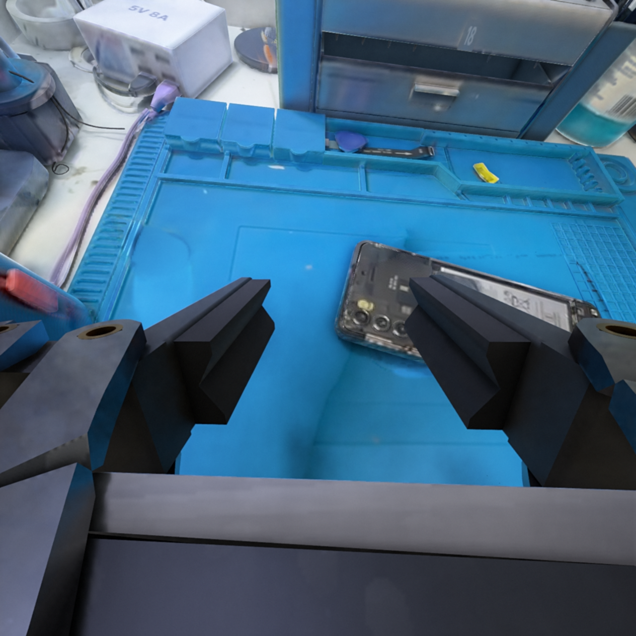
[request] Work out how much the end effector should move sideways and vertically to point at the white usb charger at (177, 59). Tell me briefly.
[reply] 12.9 centimetres to the left and 14.9 centimetres up should do it.
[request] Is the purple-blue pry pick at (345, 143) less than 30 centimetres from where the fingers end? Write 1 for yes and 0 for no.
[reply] 1
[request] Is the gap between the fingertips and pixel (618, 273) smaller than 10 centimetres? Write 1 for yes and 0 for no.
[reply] 0
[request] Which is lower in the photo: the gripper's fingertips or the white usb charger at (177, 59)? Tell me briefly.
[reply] In the photo, the gripper's fingertips appear lower than the white usb charger at (177, 59).
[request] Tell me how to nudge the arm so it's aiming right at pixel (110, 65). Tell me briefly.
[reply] Move the gripper 20.1 centimetres to the left and 15.6 centimetres up.
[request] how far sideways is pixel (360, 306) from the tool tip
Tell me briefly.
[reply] 1.5 centimetres to the right.
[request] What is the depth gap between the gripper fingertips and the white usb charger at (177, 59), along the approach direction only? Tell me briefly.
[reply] I'd say 15.8 centimetres.
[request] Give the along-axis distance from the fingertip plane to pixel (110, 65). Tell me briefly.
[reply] Approximately 17.9 centimetres.
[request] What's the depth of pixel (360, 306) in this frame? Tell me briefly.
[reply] 15.3 centimetres or so.
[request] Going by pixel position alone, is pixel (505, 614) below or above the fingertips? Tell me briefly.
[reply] In the shot, pixel (505, 614) is below the fingertips.
